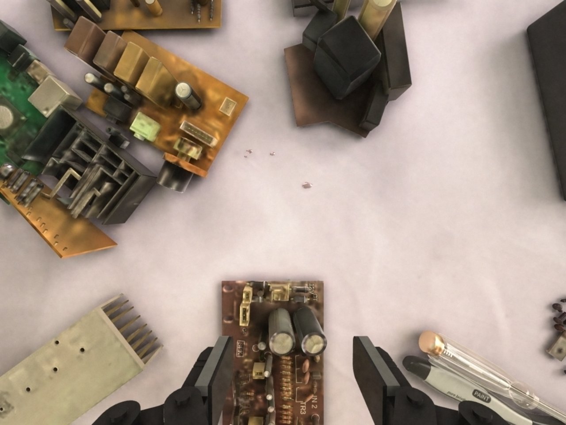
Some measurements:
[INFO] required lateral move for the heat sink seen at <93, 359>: left
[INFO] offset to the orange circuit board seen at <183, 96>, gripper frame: left 7 cm, up 15 cm and forward 3 cm
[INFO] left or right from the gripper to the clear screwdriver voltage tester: right
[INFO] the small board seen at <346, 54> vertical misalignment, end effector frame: up 17 cm
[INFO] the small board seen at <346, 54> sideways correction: right 3 cm
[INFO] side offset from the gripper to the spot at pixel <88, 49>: left 12 cm
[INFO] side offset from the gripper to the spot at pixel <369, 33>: right 5 cm
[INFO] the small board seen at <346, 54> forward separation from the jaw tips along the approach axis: 2 cm
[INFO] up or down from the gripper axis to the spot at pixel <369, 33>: up
